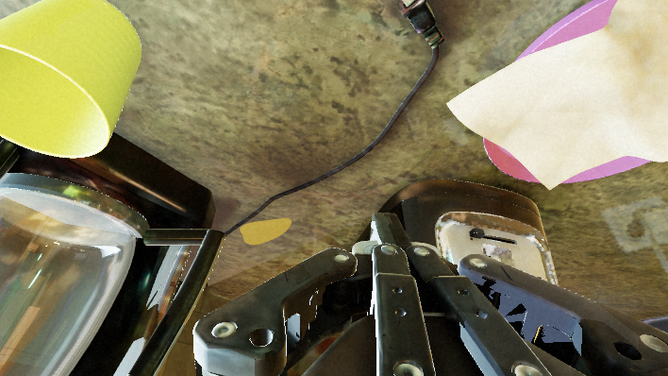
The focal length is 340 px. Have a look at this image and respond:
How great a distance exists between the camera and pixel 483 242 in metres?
0.33

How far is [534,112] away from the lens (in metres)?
0.26

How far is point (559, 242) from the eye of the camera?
461mm

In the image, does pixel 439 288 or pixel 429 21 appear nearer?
pixel 439 288

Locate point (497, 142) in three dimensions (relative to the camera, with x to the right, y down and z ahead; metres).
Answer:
(0.140, -0.039, 0.294)

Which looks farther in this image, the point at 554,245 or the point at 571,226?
the point at 554,245

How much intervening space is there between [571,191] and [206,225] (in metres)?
0.39

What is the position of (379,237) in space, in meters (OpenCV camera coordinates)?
(0.019, 0.021, 0.146)

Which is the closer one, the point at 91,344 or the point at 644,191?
the point at 91,344

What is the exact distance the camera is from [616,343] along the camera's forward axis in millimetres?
89

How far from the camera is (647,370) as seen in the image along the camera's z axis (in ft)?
0.27

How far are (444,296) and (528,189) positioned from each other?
1.078 feet

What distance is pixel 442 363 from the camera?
0.268ft

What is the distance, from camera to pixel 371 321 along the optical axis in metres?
0.10

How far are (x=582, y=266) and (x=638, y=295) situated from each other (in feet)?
0.62

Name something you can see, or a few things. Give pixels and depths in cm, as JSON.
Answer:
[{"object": "creased white sheet", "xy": [628, 70], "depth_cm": 22.0}, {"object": "yellow-green cup", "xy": [55, 57], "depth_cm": 16.3}]

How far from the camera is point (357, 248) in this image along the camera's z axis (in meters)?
0.14
